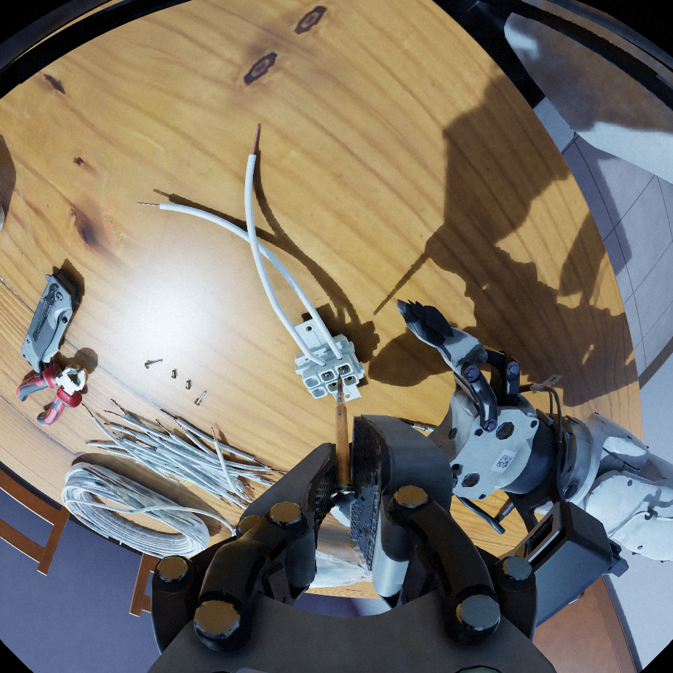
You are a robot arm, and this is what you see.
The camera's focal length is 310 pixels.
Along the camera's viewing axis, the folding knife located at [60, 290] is 17.0 cm out.
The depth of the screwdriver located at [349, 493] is 9.3 cm.
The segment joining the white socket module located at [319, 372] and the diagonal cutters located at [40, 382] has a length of 28.4 cm.
